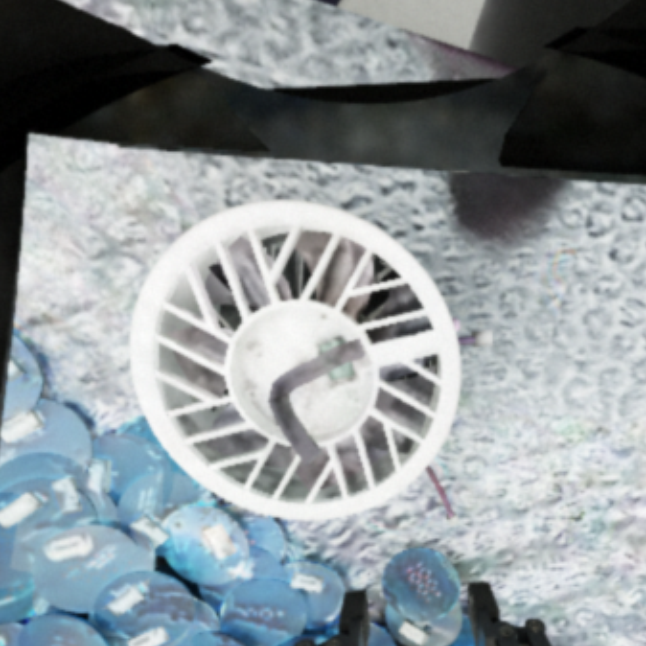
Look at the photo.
1. Tell me: the white fan housing at (313,367) or pixel (420,46), which is nearer the camera? Answer in a sentence.
Of the two, the white fan housing at (313,367) and pixel (420,46), the one nearest the camera is the white fan housing at (313,367).
2. What depth does the camera see pixel (225,167) at? Report lengths in cm. Answer in a sentence.
Pixel (225,167) is at a depth of 15.7 cm.
3. So how far away from us is pixel (313,539) in this picture? Report lengths in cm. Answer in a sentence.
In camera coordinates, pixel (313,539) has a depth of 16.0 cm.
4. Need depth of pixel (85,223) from the camera. Report lengths in cm. Answer in a sentence.
Looking through the camera, pixel (85,223) is about 16.6 cm away.
